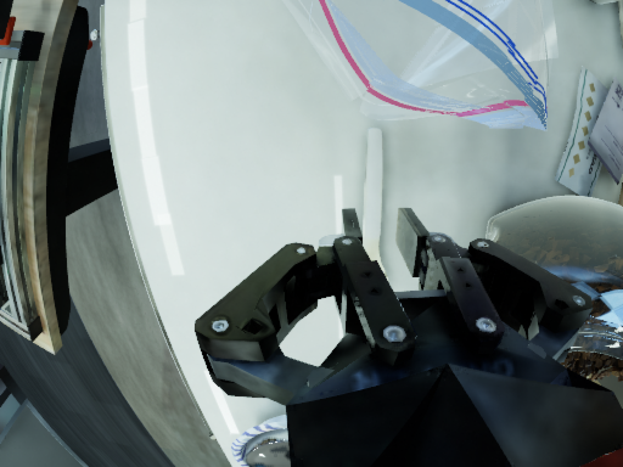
<question>With respect to the TCP, which is closer, point column 29, row 178 or point column 309, row 356? Answer in a sentence.</question>
<answer>The closer one is point column 309, row 356.</answer>
<question>Estimate the vertical offset, in the gripper's frame, from the end-effector axis to point column 183, row 117. Answer in inches. Tell me briefly.</question>
<answer>Around 2.2 inches up, I think.</answer>
<question>How far is it, along the gripper's heading, from the fingertips to point column 183, row 117? Answer in inches. Tell me briefly.</question>
<answer>Around 2.3 inches forward.</answer>
<question>What direction, left or right, puts the gripper in line with point column 183, row 117? Tell me briefly.</question>
<answer>Left, that's it.</answer>
